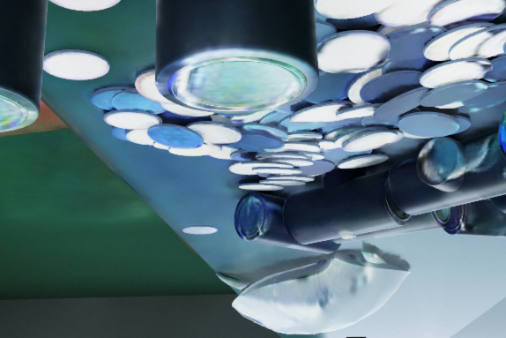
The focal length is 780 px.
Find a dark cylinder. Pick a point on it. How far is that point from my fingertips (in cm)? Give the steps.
Where the fingertips would meet: pixel (160, 292), depth ≈ 6.6 cm
Dark cylinder: pixel (439, 183), depth ≈ 58.3 cm
Forward = object depth - fingertip depth = 58.3 - 6.6 = 51.7 cm
Right of the fingertips ≈ 19.6 cm
Down from the fingertips ≈ 3.9 cm
Distance = √(forward² + right² + down²) = √(51.7² + 19.6² + 3.9²) = 55.4 cm
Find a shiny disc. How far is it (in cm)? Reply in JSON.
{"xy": [363, 54], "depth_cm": 42.8}
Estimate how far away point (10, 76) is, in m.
0.231
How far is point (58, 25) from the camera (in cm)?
42.9
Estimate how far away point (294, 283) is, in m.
1.080
